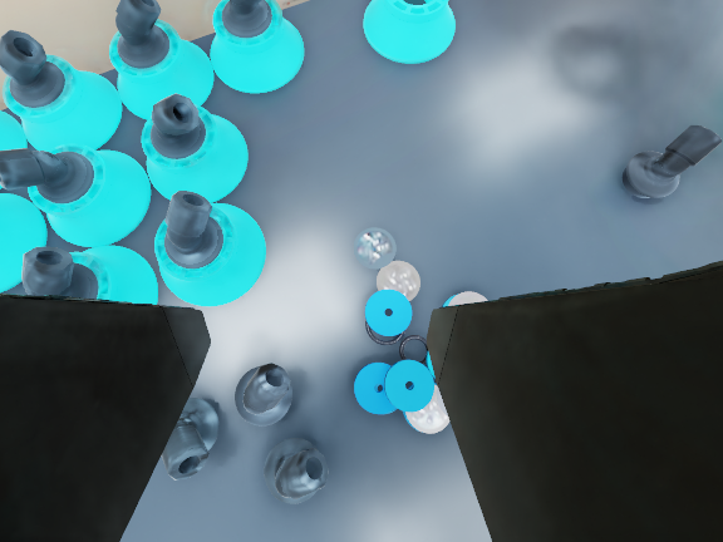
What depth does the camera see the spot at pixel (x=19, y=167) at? Roughly 15.0 cm.
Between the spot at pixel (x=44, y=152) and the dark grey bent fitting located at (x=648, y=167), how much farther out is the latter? Close to 5.0 cm.
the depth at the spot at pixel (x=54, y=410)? That's 4.2 cm.
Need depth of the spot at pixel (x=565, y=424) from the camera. Estimated at 4.0 cm.
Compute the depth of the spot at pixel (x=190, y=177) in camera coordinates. 19.0 cm.
